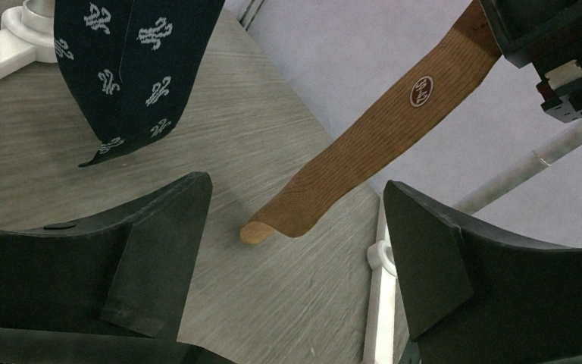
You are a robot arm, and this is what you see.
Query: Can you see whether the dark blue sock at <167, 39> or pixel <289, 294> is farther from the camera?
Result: Pixel <289, 294>.
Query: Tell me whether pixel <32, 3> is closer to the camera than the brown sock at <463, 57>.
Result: No.
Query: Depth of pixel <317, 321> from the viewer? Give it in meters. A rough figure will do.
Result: Roughly 0.37 meters.
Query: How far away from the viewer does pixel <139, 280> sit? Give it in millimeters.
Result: Roughly 90 millimeters.
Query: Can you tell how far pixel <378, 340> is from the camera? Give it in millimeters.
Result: Roughly 374 millimeters.
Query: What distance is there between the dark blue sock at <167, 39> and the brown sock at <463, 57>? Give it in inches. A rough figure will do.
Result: Roughly 7 inches.
